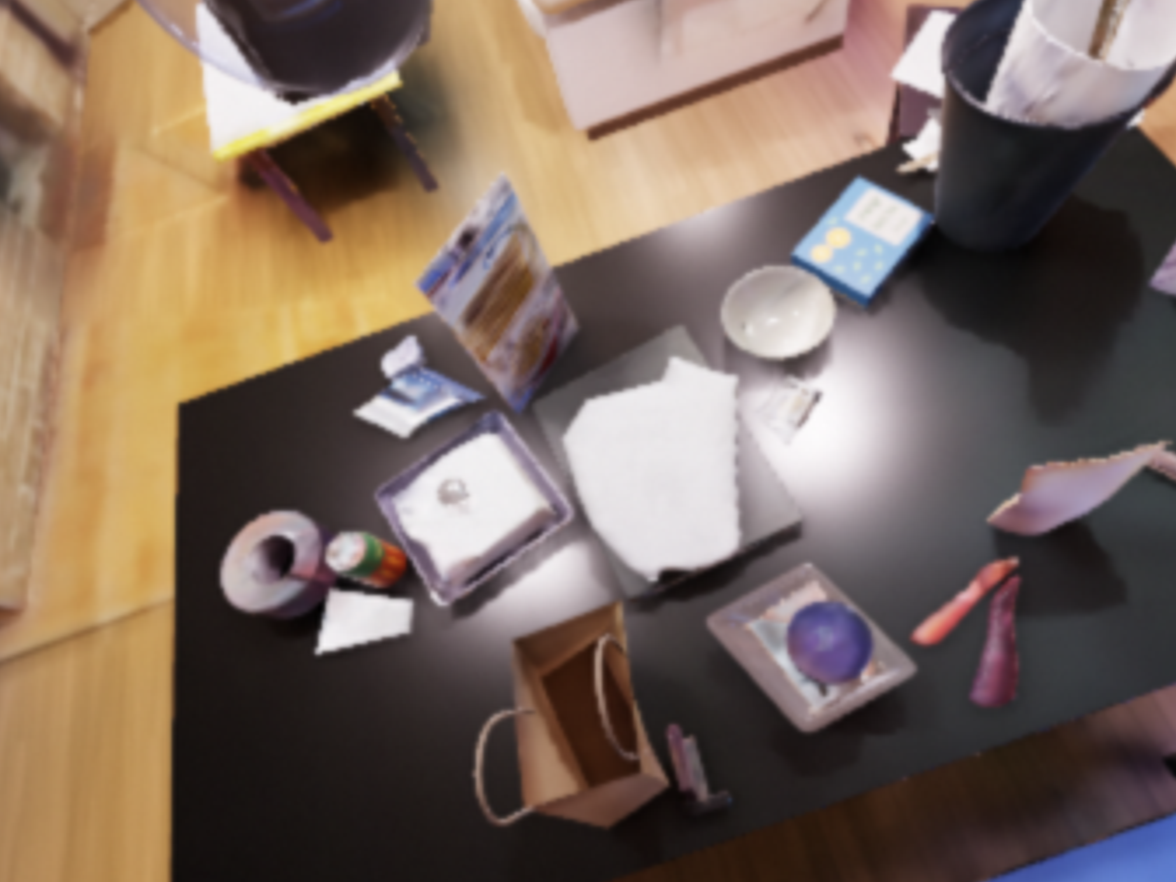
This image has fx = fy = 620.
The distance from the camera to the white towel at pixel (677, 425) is 0.910 m.
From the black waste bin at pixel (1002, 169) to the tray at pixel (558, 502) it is 0.765 m.
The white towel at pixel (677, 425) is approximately 0.238 m in width.
